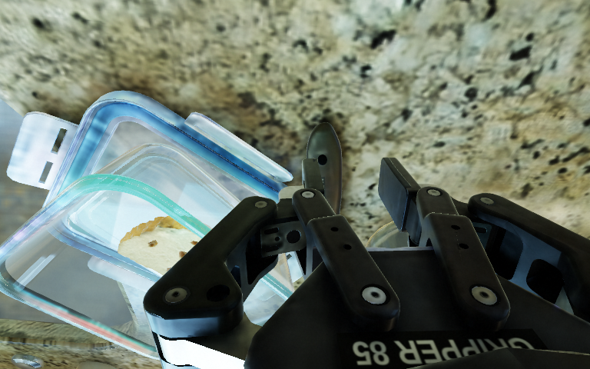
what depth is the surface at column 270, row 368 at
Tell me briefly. Roughly 67 mm.
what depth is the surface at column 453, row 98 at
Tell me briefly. Roughly 194 mm.
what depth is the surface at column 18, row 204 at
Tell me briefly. Roughly 604 mm.
